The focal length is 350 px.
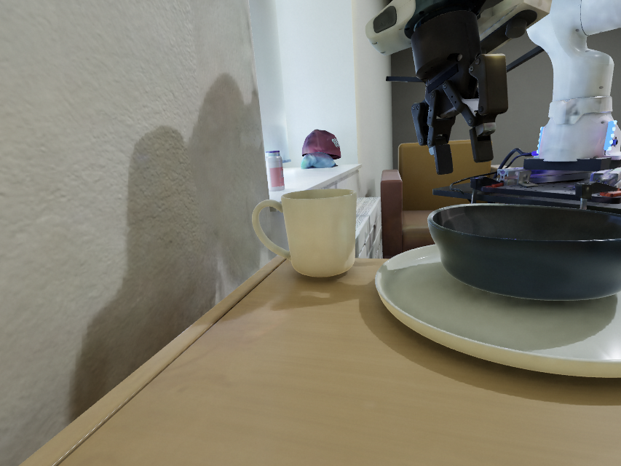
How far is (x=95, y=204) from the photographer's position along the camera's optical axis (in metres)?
0.338

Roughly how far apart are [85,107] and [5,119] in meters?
0.073

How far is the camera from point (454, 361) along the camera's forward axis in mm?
243

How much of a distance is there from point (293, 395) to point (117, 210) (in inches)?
10.54

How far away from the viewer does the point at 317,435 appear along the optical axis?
189 millimetres

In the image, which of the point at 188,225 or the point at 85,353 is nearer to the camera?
the point at 85,353

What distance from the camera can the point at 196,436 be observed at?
0.643ft

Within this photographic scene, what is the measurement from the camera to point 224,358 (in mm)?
268

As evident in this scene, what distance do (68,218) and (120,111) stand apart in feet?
0.419

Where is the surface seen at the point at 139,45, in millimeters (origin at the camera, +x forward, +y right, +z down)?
(392, -191, -210)

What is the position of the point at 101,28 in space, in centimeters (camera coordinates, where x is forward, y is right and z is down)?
(34.5, -20.5, -20.1)

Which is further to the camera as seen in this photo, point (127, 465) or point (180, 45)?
point (180, 45)

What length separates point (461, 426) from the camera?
0.188 m

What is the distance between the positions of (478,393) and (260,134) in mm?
602

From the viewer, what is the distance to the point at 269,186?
3.034ft

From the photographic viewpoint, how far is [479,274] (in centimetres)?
29.4
